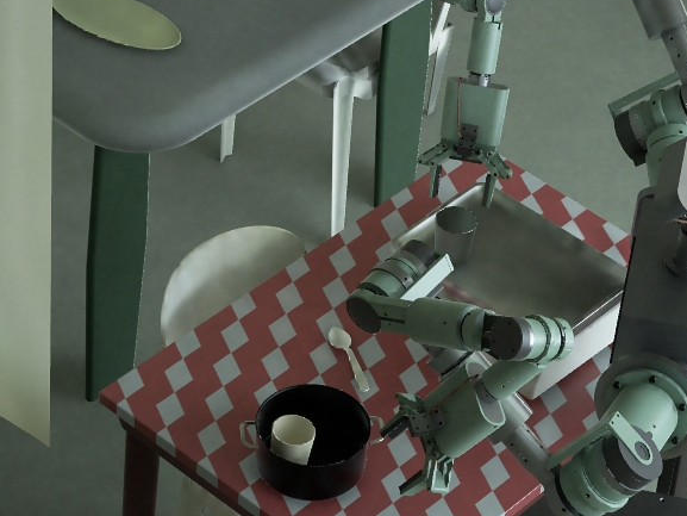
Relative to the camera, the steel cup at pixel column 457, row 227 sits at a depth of 4.4 m.
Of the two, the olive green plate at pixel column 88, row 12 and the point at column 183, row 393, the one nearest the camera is the point at column 183, row 393.
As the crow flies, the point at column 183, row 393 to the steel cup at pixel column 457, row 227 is 0.5 m.
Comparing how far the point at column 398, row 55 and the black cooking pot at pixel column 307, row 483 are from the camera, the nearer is the black cooking pot at pixel column 307, row 483.
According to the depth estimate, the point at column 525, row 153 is 5.9 m from the camera.
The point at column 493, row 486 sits 4.1 m from the camera.
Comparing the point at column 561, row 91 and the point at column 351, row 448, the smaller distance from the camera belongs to the point at column 351, row 448.
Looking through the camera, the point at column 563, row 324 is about 3.5 m away.
